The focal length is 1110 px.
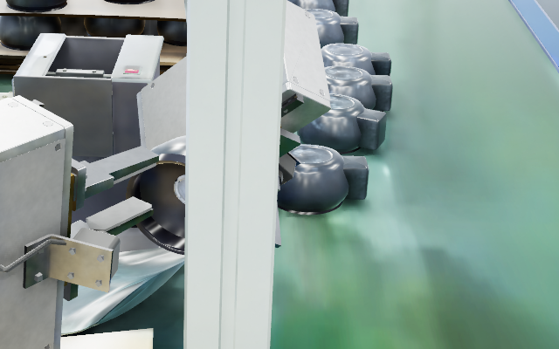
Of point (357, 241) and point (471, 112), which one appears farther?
point (471, 112)

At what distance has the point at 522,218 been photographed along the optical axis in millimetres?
1103

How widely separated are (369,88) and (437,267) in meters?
0.36

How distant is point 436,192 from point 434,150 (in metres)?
0.11

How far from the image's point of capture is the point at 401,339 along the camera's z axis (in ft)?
2.94

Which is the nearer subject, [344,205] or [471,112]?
[344,205]

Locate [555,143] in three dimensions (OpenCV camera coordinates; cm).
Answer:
(31.8, -3.6, 128.0)

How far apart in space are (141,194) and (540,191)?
557 mm

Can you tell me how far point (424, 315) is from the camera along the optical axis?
36.67 inches

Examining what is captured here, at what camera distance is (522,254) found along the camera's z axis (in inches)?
40.77

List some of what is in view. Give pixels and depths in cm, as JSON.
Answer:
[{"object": "aluminium post", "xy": [230, 290], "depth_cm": 52.6}]

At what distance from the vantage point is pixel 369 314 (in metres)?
0.93

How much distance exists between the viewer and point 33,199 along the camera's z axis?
573 millimetres

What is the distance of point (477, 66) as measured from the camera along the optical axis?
151.3cm

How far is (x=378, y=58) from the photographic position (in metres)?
1.39

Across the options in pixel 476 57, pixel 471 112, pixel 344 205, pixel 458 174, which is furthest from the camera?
pixel 476 57

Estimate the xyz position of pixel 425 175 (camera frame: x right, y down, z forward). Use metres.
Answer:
(0.156, 0.001, 1.185)

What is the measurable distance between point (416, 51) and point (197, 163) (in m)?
1.10
